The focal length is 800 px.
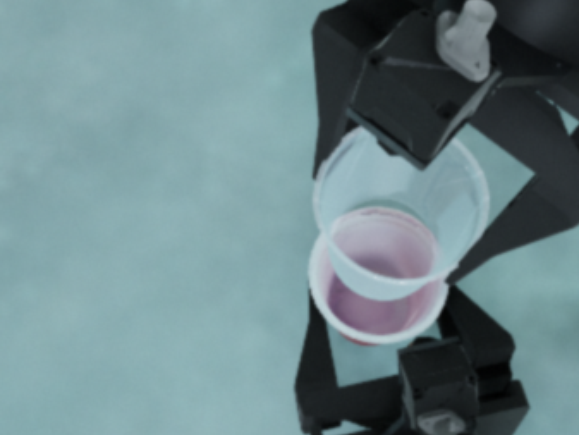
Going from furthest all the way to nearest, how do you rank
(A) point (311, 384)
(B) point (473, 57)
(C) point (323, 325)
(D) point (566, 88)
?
(C) point (323, 325) > (A) point (311, 384) > (D) point (566, 88) > (B) point (473, 57)

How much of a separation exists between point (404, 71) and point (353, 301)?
0.31 meters

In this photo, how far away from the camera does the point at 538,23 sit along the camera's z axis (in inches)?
9.32

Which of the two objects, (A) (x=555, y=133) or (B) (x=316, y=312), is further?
(B) (x=316, y=312)

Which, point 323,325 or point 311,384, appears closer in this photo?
point 311,384

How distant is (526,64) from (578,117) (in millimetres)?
25

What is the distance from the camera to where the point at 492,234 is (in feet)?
0.91

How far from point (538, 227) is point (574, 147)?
0.03 meters

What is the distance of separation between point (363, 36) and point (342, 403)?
0.571ft

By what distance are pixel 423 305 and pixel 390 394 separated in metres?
0.07

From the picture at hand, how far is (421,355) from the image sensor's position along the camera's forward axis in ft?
1.00

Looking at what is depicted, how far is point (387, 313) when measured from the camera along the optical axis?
0.47m

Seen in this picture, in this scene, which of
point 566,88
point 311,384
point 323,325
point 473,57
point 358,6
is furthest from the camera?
point 323,325

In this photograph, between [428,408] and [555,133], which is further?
[428,408]

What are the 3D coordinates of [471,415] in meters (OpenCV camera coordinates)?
(0.070, 0.076, 0.300)

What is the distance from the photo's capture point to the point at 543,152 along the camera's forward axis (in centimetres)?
24.7

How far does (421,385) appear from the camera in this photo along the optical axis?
0.953ft

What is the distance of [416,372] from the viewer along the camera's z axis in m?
0.30

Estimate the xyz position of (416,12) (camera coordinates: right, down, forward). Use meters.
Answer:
(0.031, -0.049, 0.191)

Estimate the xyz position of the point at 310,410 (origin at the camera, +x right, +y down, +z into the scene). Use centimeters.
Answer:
(0.9, 8.8, 36.3)

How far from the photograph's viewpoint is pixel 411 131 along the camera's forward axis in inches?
7.48

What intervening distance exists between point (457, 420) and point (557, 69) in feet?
0.45

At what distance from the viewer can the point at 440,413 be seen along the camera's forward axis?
29.5 centimetres
